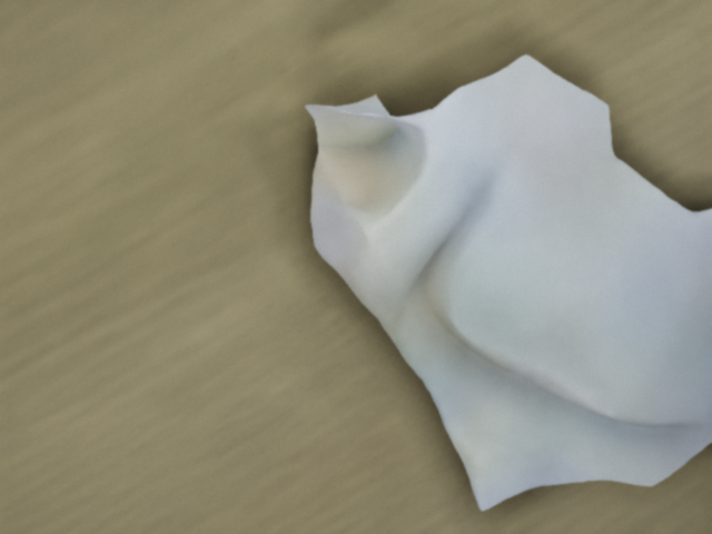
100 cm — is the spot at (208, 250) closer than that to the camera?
yes
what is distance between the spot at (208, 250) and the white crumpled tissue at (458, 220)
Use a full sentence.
The white crumpled tissue at (458, 220) lies at a distance from the spot at (208, 250) of about 6.0 cm.
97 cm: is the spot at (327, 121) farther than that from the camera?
no
